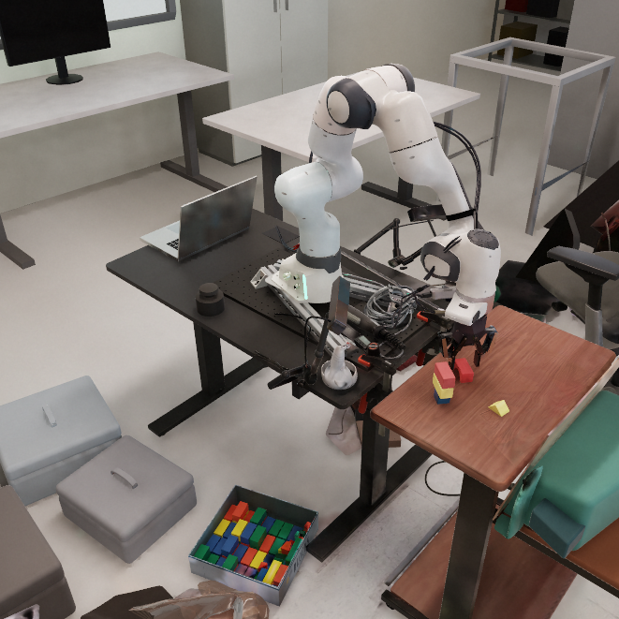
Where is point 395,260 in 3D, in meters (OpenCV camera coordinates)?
(0.267, -0.151, 2.107)

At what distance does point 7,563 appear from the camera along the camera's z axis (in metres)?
1.838

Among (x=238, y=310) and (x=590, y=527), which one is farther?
(x=238, y=310)

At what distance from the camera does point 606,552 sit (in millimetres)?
1394

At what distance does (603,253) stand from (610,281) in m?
0.222

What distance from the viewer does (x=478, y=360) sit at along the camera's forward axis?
1.635 meters

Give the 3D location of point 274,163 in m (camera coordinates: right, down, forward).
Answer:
(-0.163, -0.689, 3.226)

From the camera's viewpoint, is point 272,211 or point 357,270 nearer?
point 357,270

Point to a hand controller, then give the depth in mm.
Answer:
[333,368], 1660 mm

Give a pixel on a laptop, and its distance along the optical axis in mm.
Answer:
[175, 239], 2303 mm

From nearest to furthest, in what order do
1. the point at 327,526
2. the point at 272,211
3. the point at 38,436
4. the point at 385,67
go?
the point at 385,67
the point at 327,526
the point at 38,436
the point at 272,211

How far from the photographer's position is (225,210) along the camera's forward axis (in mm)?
2220

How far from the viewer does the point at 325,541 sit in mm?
2092

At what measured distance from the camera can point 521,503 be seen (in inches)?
53.73

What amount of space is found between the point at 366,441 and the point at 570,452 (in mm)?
754

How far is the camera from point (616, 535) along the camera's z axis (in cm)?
143.0

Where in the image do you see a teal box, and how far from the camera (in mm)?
(568, 512), 1342 mm

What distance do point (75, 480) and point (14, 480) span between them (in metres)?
0.207

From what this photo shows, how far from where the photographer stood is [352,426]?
2.559 m

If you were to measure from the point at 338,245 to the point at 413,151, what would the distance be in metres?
0.487
